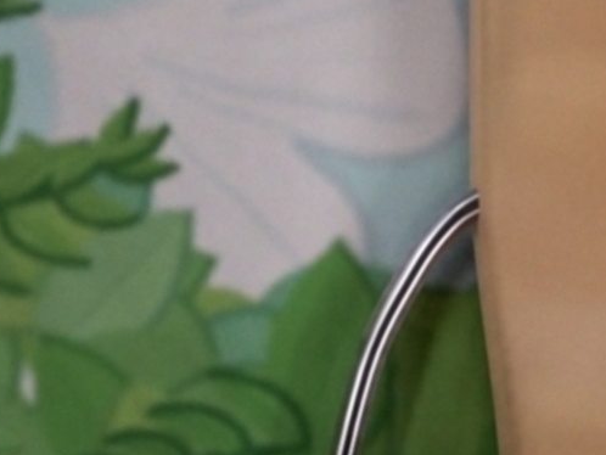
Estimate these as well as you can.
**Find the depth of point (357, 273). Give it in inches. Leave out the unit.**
5.2

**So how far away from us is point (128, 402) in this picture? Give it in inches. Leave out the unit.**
5.3

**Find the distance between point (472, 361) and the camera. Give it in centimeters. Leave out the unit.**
13.0

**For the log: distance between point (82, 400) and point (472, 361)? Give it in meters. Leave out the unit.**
0.070

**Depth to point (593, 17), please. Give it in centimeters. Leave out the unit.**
11.6

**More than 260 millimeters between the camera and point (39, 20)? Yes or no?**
no

